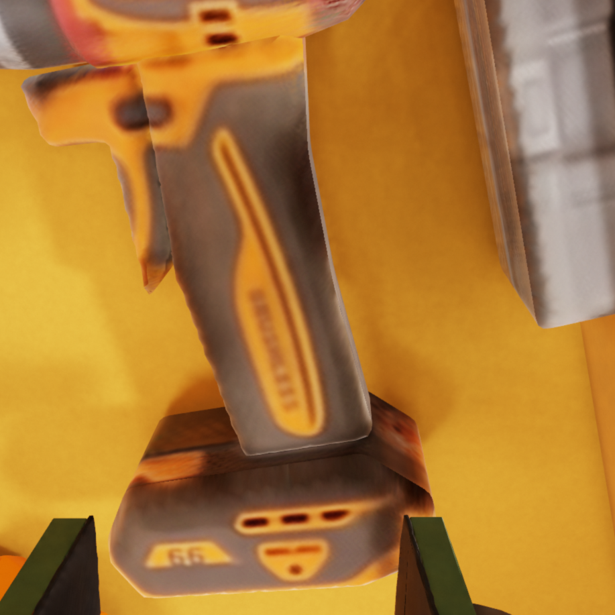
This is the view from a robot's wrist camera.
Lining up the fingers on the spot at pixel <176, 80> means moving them 2.1 centimeters to the left and 10.8 centimeters up.
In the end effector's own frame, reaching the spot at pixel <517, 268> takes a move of 7.3 centimeters to the right, 5.6 centimeters up and 5.2 centimeters forward.
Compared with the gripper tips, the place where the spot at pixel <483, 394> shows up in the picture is higher.
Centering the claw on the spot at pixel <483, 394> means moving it 7.8 centimeters to the right and 0.1 centimeters up.
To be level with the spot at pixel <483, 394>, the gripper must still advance 10.2 centimeters.
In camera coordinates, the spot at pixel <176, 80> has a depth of 18.6 centimeters.
